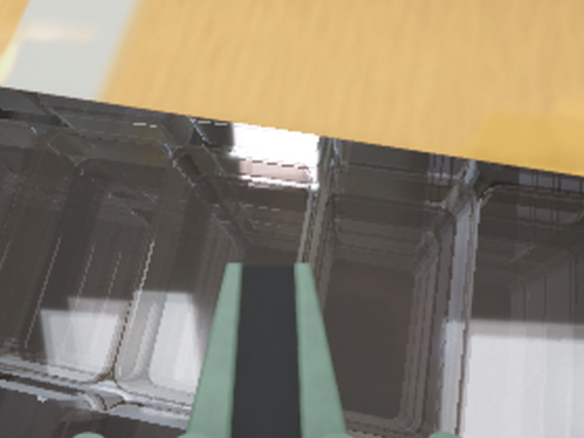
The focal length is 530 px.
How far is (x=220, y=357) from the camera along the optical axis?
0.119 meters

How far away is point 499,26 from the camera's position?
0.194 m

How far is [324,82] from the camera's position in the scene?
7.60 inches

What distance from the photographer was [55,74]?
20.4 cm

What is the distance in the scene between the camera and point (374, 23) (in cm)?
19.9

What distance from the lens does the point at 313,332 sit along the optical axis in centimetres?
12.5

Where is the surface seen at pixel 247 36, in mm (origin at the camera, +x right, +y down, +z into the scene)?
(-18, -71, 202)

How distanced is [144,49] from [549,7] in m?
0.153

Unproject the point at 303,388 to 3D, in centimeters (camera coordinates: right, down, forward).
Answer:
(0.2, 3.5, 11.3)

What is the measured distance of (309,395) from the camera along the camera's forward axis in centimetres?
11.2

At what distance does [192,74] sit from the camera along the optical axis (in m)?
0.199

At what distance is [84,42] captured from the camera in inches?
8.19

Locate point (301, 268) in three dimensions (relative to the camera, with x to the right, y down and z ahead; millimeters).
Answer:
(2, 13, 142)
